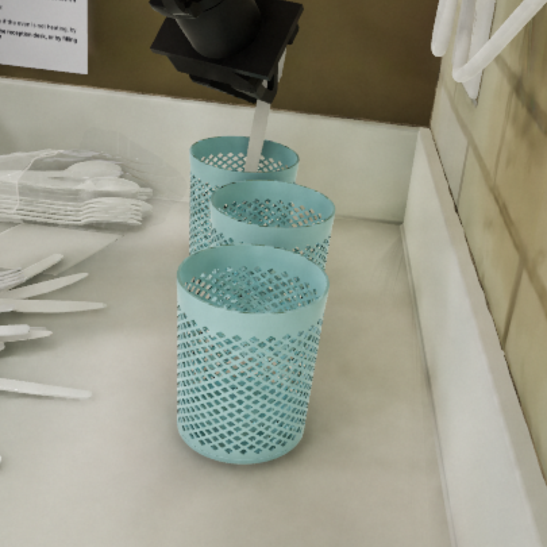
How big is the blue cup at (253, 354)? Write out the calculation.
Actual size: about 13.8 cm
Endpoints: (253, 244), (253, 463)
Apparent size = 463 - 244 = 219 px
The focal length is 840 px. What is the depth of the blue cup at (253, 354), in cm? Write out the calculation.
Distance = focal length * actual size / apparent size = 840 * 13.8 / 219 = 52.9 cm
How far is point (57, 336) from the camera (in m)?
0.62
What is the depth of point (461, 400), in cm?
51.3
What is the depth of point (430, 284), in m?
0.68
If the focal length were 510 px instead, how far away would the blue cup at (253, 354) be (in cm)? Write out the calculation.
Distance = focal length * actual size / apparent size = 510 * 13.8 / 219 = 32.1 cm
